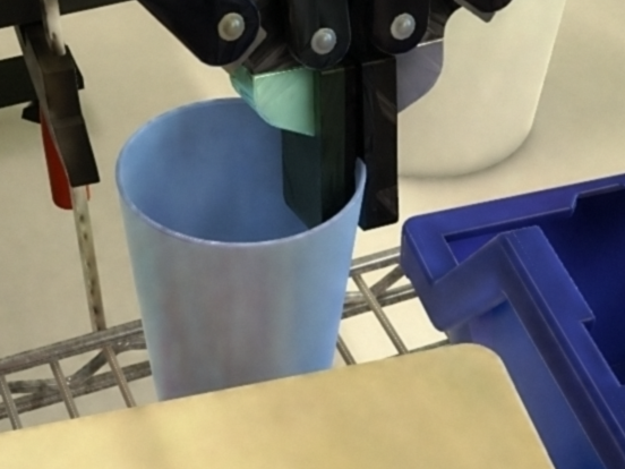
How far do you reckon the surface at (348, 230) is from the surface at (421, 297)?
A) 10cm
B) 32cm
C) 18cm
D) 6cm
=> C)
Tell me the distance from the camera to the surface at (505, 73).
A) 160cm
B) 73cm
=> A)
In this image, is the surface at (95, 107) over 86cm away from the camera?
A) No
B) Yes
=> B)
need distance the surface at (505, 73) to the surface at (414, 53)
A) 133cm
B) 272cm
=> A)
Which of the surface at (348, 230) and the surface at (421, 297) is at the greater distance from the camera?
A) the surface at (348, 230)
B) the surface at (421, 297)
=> B)
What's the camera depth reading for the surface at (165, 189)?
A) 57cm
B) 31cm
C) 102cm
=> B)
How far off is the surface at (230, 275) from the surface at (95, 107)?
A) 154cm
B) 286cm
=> A)
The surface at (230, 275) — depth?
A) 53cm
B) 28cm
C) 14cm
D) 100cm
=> B)
